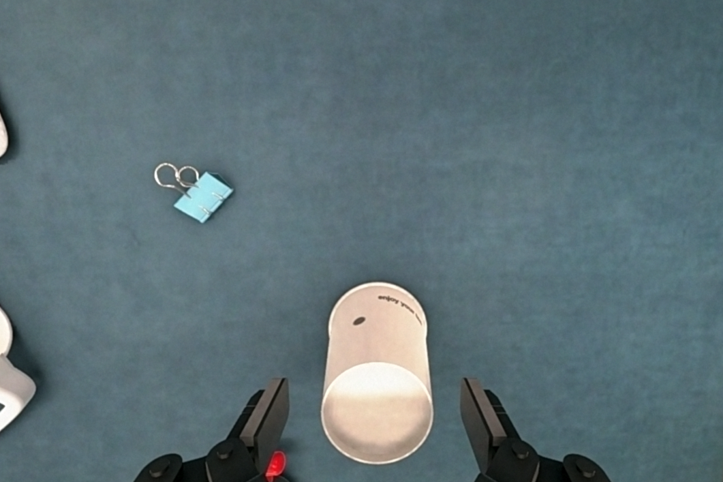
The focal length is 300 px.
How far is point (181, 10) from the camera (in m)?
0.20
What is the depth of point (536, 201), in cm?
21.7
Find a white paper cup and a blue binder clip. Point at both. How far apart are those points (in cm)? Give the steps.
White paper cup: at (362, 350), depth: about 14.9 cm
Blue binder clip: at (208, 198), depth: about 20.7 cm
Gap across the image: about 13.7 cm
Depth gap = 20.7 - 14.9 = 5.8 cm
Straight-line distance = sqrt(gap across the image^2 + depth gap^2) = sqrt(13.7^2 + 5.8^2) = 14.9 cm
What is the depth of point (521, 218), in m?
0.22
